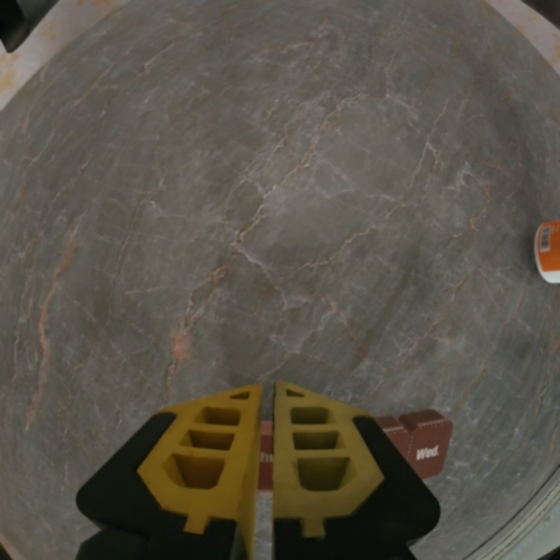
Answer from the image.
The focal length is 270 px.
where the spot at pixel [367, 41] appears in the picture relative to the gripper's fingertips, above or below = above
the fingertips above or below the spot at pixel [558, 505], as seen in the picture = above
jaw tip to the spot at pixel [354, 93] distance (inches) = 7.1
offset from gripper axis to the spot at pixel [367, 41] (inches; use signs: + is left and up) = [-2.8, 7.6]
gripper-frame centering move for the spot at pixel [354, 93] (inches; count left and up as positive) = [-2.1, 5.2]
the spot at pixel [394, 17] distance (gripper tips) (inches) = 12.1
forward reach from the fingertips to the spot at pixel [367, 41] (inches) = 5.4
